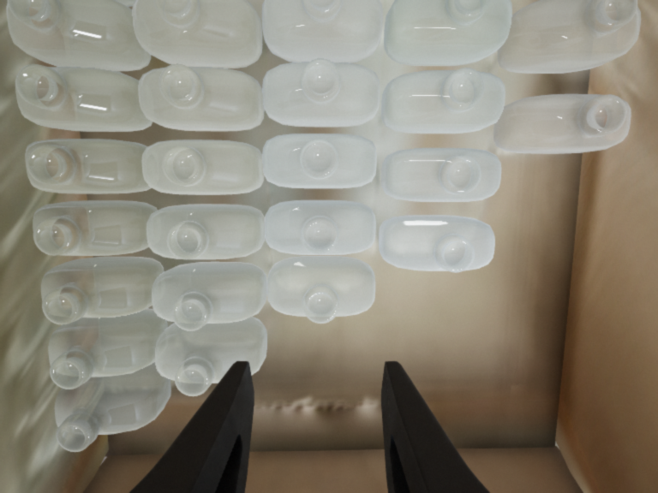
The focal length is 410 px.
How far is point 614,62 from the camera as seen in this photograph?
0.142 meters

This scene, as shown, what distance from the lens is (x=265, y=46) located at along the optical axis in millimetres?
155

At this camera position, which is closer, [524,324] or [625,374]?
[625,374]

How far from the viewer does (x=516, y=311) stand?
6.83 inches

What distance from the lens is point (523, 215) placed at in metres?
0.167

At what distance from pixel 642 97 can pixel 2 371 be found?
213mm

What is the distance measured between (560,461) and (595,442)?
3.2 cm

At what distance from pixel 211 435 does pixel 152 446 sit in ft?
0.465

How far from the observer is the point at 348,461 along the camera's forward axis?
17.7cm

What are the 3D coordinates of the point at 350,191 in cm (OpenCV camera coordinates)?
(0.9, -2.2, 16.4)

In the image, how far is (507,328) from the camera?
17.5cm

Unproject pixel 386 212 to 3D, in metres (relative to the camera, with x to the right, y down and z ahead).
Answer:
(0.024, -0.014, 0.166)

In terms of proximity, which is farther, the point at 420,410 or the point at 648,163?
the point at 648,163

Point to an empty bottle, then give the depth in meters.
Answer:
[88, 228], 0.130 meters

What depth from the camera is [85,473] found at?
6.44 inches

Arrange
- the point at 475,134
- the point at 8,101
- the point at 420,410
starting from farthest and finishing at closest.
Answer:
1. the point at 475,134
2. the point at 8,101
3. the point at 420,410

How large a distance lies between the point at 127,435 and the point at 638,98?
236 millimetres

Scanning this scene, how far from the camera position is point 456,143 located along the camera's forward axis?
0.162m
